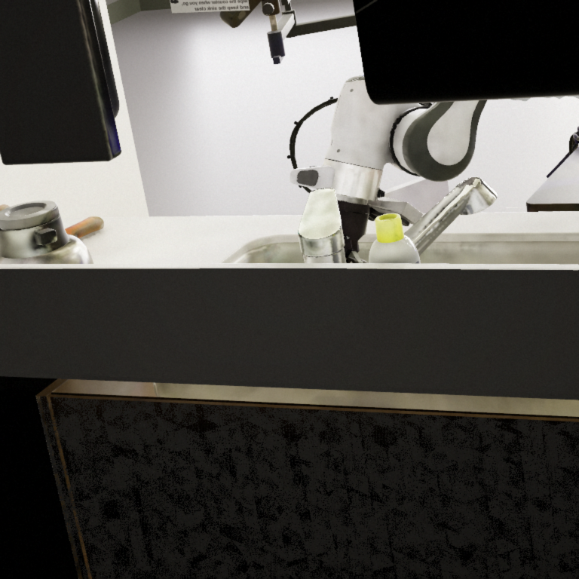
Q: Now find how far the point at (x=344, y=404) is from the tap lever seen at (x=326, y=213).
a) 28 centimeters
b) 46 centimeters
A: a
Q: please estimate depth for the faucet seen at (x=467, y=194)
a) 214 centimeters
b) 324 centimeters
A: a
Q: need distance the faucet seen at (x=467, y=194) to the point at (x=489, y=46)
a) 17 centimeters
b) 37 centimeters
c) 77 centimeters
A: b
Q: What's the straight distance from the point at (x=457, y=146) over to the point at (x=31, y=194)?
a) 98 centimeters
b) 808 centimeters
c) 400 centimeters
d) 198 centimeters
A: d
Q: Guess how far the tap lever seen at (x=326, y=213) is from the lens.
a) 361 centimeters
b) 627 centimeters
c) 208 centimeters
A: c
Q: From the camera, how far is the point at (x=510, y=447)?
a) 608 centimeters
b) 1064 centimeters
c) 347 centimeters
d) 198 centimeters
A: d
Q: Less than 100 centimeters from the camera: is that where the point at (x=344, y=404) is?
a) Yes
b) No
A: b
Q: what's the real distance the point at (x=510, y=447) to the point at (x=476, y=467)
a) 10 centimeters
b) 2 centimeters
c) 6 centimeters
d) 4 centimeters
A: c
